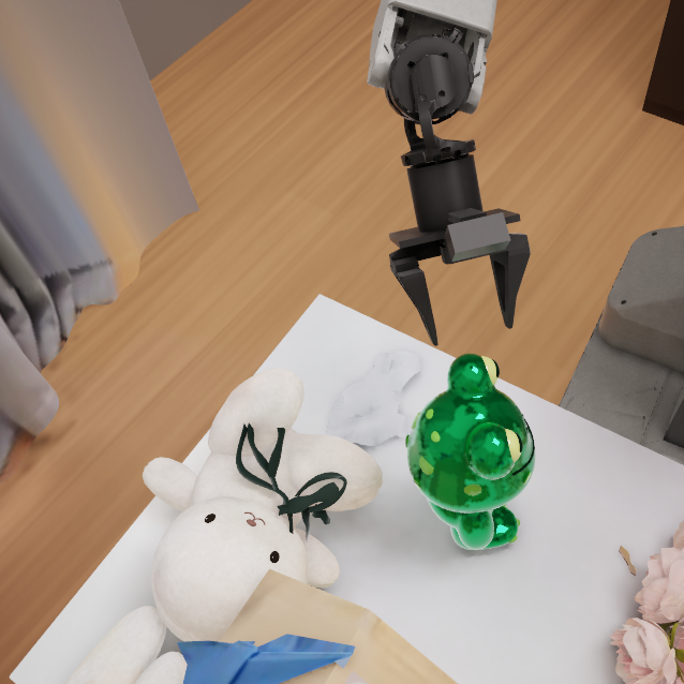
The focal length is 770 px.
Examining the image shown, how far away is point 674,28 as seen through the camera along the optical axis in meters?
1.942

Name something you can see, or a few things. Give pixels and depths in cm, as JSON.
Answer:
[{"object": "blue folded sheet", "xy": [271, 666], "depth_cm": 57.9}, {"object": "pink flower", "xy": [641, 652], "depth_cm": 72.3}, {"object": "crumpled white wipe", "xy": [372, 418], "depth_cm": 94.4}, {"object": "green bear figurine", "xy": [466, 441], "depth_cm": 65.2}]

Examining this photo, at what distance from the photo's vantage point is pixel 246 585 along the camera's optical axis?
0.725 meters

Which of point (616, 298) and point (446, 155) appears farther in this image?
point (616, 298)

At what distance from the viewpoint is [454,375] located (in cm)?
67.6

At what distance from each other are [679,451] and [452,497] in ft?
2.754

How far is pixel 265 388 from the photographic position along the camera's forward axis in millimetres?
788

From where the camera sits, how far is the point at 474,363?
2.197ft

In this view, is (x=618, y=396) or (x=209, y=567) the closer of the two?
(x=209, y=567)

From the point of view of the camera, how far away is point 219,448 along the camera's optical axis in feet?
2.751

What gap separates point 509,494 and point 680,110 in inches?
71.02

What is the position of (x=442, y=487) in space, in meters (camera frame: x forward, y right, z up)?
(0.689, 0.090, -0.130)

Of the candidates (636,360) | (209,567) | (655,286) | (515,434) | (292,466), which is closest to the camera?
(515,434)

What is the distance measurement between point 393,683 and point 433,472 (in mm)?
180

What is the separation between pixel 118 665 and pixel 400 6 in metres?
0.666

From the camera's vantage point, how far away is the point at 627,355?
4.864 feet

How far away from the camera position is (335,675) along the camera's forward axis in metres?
0.561

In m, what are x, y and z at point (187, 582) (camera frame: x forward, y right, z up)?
(0.726, -0.146, -0.227)
